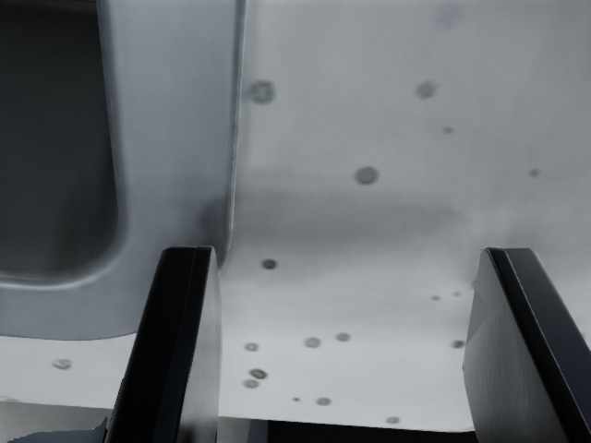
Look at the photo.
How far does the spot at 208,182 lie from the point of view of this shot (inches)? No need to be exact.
3
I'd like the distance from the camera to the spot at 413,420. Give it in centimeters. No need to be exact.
12
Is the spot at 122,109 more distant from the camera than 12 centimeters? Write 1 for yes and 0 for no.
0
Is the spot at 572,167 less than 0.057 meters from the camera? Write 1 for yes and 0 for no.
0
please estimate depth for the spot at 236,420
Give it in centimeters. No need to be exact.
124
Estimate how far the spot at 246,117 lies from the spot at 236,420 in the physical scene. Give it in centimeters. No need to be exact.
124
